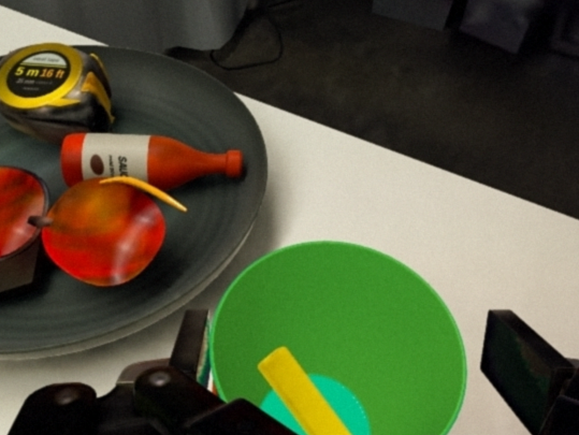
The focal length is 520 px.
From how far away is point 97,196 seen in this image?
0.935 feet

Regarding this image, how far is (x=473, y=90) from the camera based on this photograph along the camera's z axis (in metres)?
1.79

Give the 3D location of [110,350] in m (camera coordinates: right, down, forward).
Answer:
(-0.095, 0.070, 0.271)

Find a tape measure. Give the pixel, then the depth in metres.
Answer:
(49, 104), 0.327 metres

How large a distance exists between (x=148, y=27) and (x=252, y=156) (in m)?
1.26

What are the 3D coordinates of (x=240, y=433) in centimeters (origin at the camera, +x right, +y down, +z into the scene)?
(-0.9, 3.8, 8.9)

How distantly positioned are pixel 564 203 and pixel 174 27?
4.186 feet

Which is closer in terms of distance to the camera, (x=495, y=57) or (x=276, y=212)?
(x=276, y=212)

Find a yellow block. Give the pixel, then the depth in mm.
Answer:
(305, 404), 198 mm

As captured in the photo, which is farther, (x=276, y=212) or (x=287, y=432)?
(x=276, y=212)

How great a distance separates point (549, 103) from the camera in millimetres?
1768

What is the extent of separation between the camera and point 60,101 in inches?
12.92

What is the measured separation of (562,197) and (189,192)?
1407mm

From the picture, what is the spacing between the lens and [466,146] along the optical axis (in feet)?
5.24

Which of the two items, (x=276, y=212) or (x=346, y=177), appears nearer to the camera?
(x=276, y=212)

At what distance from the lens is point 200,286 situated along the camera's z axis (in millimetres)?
262

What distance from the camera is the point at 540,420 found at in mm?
130

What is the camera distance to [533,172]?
1539 mm

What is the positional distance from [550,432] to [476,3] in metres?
2.03
